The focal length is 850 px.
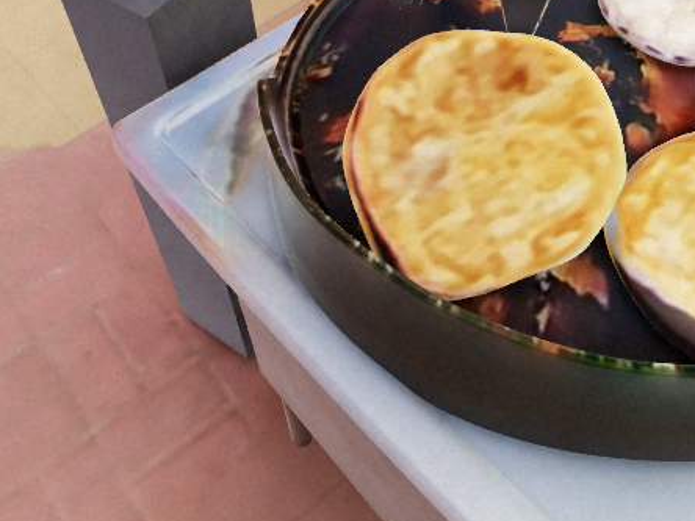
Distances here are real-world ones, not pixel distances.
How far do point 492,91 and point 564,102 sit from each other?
1.82 inches

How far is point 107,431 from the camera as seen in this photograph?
1.346 metres

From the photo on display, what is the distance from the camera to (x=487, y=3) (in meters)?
0.762

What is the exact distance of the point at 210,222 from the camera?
2.258ft

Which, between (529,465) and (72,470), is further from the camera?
(72,470)

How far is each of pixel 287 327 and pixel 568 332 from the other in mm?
196

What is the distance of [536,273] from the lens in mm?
566

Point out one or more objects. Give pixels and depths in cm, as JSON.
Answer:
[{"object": "golden pancake", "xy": [464, 176], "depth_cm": 56.8}]

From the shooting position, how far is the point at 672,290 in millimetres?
552

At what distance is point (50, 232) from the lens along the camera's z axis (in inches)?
60.83

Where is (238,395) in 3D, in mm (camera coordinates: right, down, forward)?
(-174, 210, 1372)

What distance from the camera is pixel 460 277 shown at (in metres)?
0.570

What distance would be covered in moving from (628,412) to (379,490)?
0.511 m

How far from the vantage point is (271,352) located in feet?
3.440

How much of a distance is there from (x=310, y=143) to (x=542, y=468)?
0.293 metres

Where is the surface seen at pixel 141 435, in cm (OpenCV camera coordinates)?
(-32.1, 26.9, 134.1)

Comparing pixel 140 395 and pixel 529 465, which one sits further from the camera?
pixel 140 395

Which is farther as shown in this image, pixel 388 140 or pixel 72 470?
pixel 72 470
